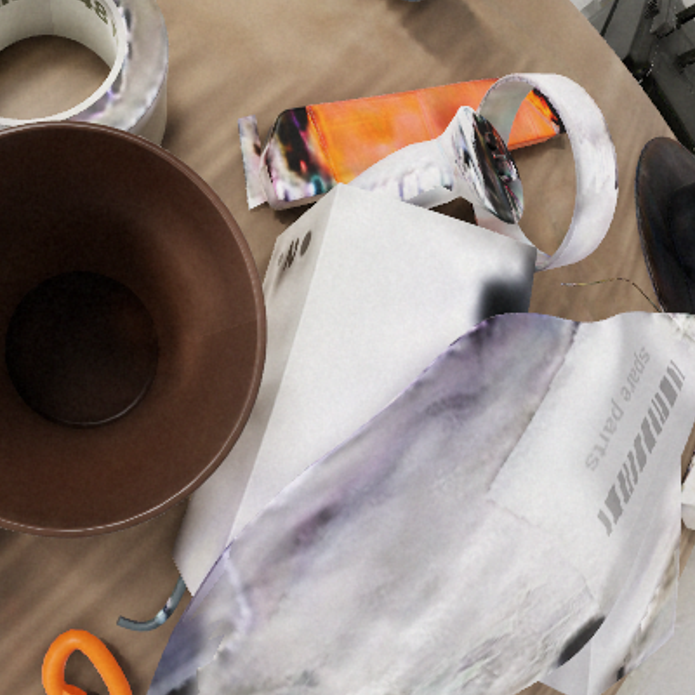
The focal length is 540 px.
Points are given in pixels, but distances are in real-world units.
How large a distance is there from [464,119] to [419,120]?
0.042 m

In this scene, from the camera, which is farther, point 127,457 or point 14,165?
point 127,457

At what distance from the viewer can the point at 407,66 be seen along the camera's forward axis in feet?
0.969

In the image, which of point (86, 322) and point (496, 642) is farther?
point (86, 322)

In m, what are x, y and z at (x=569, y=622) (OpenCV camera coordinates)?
(0.096, 0.115, 0.195)

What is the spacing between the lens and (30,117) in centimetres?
19.8

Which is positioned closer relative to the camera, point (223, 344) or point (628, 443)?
point (223, 344)

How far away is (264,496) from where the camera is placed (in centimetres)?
16.5

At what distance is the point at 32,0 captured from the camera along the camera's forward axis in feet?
0.568

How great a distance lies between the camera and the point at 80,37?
204mm

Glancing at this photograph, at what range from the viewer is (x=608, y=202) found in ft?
0.704

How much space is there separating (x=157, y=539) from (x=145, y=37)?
213mm

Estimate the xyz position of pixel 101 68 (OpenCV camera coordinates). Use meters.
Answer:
(-0.115, -0.134, 0.214)

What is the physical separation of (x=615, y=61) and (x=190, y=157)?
0.414 m

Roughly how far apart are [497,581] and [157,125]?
0.737ft

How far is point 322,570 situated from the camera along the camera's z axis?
6.40 inches

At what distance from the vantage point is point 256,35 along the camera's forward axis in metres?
0.252

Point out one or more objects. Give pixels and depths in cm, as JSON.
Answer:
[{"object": "plastic bag", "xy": [430, 617], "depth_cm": 17.1}, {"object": "dark brown cup", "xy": [141, 365], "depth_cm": 21.2}]
